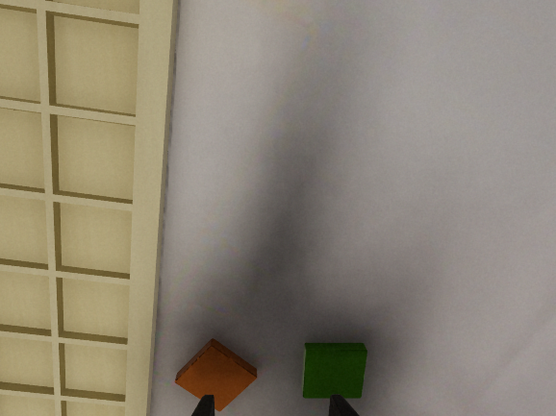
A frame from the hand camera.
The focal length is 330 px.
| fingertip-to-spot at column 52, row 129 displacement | 0.07 m left, 0.08 m up, 0.03 m forward |
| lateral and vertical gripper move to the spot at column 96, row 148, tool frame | 0.06 m left, 0.07 m up |
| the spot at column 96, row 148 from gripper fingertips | 0.10 m |
